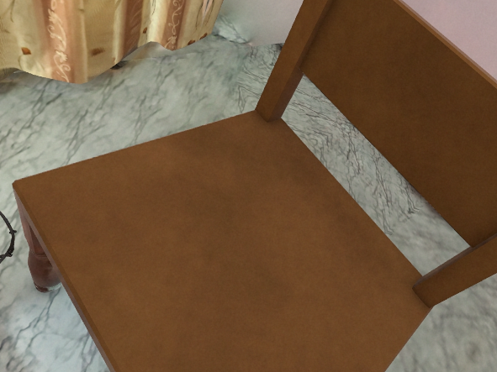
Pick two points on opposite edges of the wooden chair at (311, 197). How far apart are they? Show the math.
Actual size ≈ 67.4 cm
Edges: (103, 359), (480, 67)
Size in the image = sqrt((480 - 103)^2 + (359 - 67)^2) = 477 px
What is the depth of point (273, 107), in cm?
85.4
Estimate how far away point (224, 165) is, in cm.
75.5
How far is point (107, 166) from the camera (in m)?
0.648
